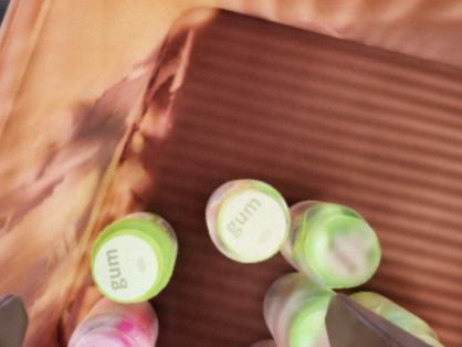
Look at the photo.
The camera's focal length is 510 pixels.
- Need the left-right offset of point <44, 72> wrt the fingertips. Measure in inches. No need to be exact. Leave out the unit. Count right as positive.
= -2
- To center the gripper on the small green container at <150, 221>, go left or right?
= left
- Which way must you shift to be aligned with point <399, 197>: left or right?
= right
